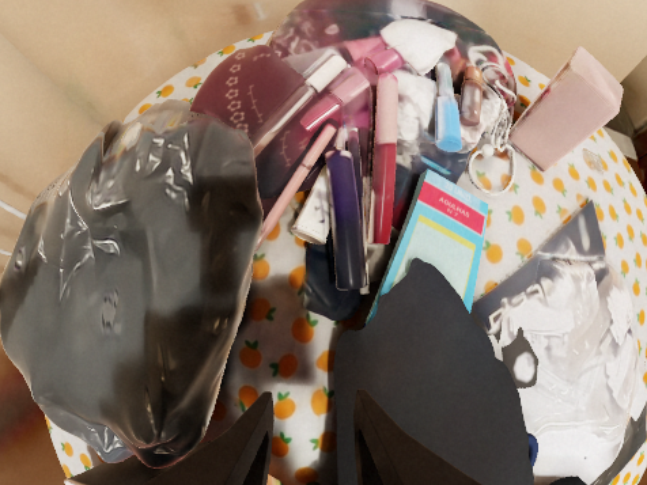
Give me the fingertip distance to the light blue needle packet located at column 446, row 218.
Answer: 166 millimetres
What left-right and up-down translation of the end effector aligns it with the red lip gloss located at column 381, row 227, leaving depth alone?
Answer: 45 millimetres right, 40 millimetres up
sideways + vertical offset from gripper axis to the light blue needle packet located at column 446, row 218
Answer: 95 millimetres right, 48 millimetres up
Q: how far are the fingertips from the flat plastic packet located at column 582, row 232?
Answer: 305 millimetres
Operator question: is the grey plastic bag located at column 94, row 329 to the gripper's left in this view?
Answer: yes
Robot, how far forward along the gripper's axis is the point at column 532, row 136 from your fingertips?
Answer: 164 millimetres
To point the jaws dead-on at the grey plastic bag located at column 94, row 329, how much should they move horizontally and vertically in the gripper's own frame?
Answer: 149 millimetres left, 11 millimetres down
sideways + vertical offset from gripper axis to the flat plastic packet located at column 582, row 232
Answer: 265 millimetres right, 45 millimetres up
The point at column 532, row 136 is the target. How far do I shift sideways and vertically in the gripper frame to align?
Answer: 199 millimetres right, 128 millimetres up
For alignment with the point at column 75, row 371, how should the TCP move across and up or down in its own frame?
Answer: 159 millimetres left, 31 millimetres down
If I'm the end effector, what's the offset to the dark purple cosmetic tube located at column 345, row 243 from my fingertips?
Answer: 19 millimetres right, 31 millimetres up, 111 millimetres forward
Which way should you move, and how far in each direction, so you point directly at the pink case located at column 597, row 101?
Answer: 208 millimetres right, 158 millimetres up
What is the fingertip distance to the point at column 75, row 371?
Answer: 166 millimetres
